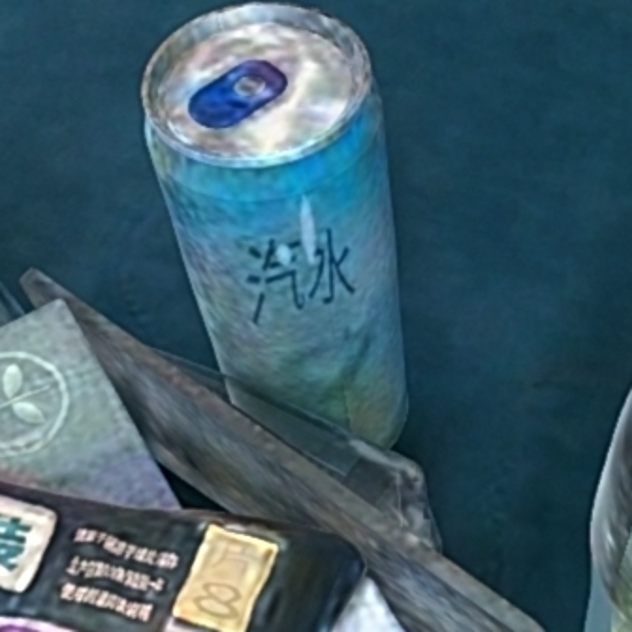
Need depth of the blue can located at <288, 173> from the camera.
275 millimetres
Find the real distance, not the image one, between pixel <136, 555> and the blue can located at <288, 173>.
94 millimetres
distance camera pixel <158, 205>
471 millimetres
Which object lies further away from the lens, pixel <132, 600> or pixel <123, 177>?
pixel <123, 177>
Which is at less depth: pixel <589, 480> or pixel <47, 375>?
pixel <47, 375>
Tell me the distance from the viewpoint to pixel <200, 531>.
246 millimetres
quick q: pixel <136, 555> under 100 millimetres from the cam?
nope
